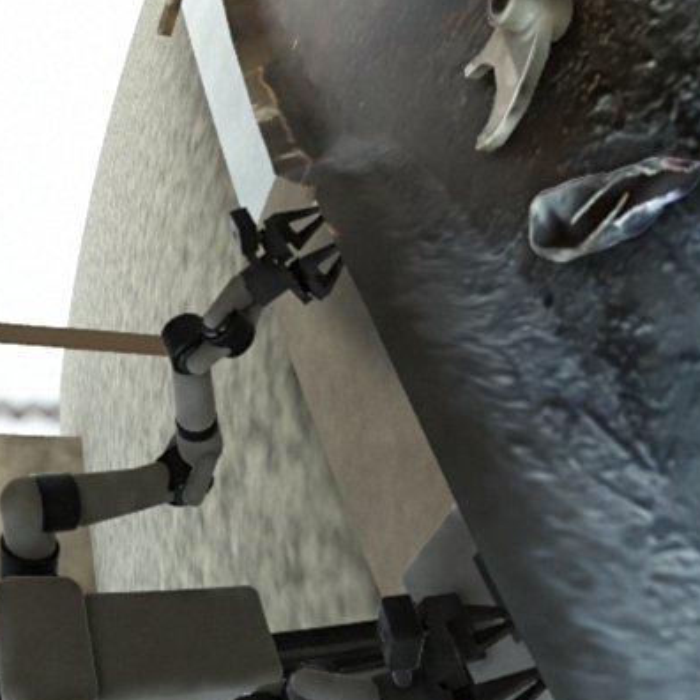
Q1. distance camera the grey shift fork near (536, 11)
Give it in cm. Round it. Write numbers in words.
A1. Nineteen centimetres

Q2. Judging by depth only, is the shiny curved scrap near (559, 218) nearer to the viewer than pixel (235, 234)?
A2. Yes

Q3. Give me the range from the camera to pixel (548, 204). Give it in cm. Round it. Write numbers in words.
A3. Nineteen centimetres

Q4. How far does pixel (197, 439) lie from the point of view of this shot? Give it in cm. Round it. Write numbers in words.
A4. Ninety-six centimetres

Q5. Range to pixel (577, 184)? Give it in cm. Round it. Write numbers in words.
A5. Eighteen centimetres

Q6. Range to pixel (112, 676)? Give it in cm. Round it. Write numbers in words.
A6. Eighty centimetres

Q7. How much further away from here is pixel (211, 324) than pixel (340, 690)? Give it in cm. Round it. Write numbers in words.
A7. Thirty-three centimetres

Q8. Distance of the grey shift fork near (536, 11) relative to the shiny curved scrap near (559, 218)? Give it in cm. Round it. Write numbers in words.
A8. Seven centimetres

